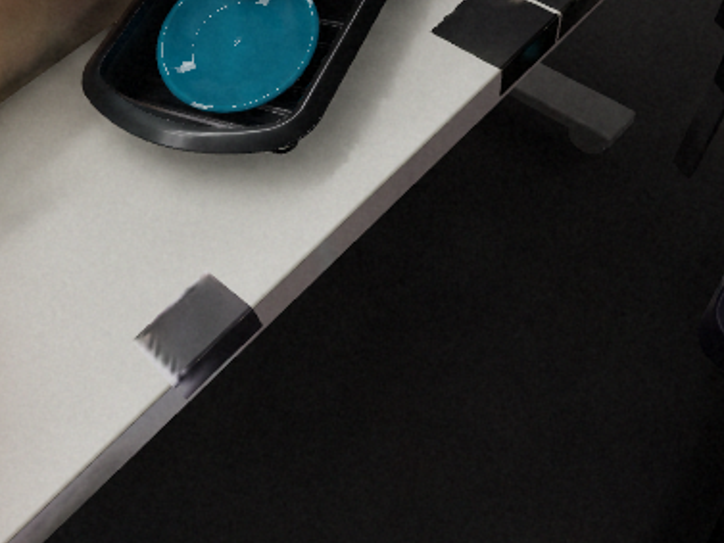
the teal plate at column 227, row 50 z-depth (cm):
41
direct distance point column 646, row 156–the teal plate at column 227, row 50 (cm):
101
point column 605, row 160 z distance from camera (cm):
126
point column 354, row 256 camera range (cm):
123
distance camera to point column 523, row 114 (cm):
133
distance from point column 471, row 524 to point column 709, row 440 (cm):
34
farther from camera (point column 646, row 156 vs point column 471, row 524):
point column 646, row 156
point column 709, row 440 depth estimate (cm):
105
